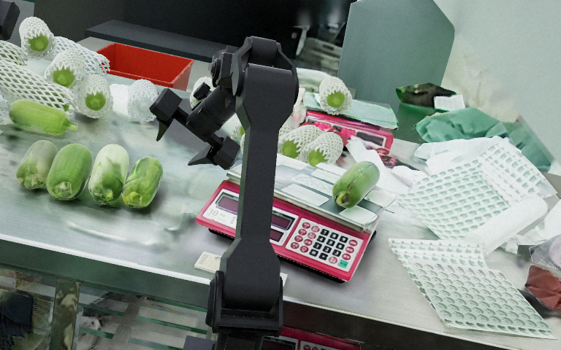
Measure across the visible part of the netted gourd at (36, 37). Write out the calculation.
Real size ≈ 8.5 cm
Endpoints: (21, 40), (53, 35)
Apparent size = sqrt((53 - 21)^2 + (40 - 35)^2) = 32 px
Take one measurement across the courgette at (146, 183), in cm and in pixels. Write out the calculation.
Real size ≈ 6.3 cm
Endpoints: (128, 175), (157, 189)
Apparent size = sqrt((157 - 128)^2 + (189 - 175)^2) = 32 px
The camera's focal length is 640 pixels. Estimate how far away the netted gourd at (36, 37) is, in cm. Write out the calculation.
Depth = focal length * real size / apparent size = 640 * 8.5 / 32 = 170.0 cm
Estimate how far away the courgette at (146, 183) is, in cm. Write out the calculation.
Depth = focal length * real size / apparent size = 640 * 6.3 / 32 = 126.0 cm
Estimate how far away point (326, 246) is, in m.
1.12
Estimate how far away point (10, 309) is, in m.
1.63
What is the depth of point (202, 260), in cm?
109.0
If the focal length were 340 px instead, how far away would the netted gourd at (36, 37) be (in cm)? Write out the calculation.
Depth = focal length * real size / apparent size = 340 * 8.5 / 32 = 90.3 cm
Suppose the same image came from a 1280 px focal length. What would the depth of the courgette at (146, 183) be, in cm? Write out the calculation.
Depth = focal length * real size / apparent size = 1280 * 6.3 / 32 = 252.0 cm
